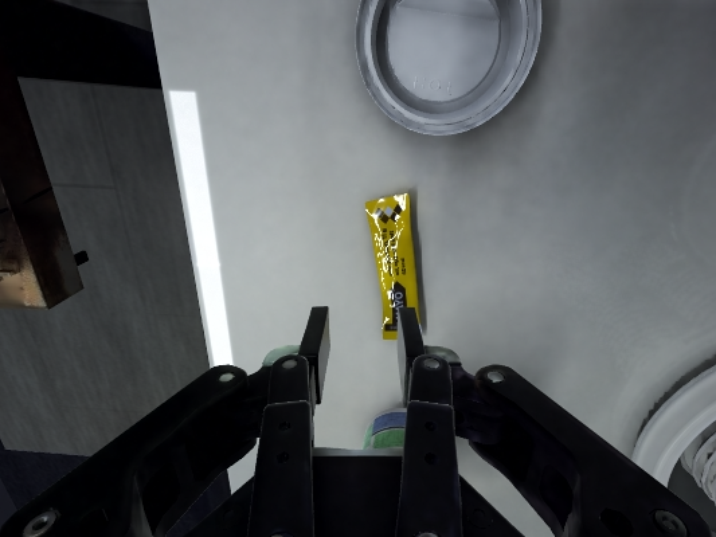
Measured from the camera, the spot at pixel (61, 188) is 119 centimeters away.
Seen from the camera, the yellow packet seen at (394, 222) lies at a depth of 25 centimeters.
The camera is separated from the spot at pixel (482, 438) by 11 centimeters.
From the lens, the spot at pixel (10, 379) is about 154 centimeters away.
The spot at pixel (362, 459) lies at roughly 9 centimeters from the camera.
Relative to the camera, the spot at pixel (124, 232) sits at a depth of 123 centimeters.
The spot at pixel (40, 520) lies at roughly 7 centimeters from the camera.
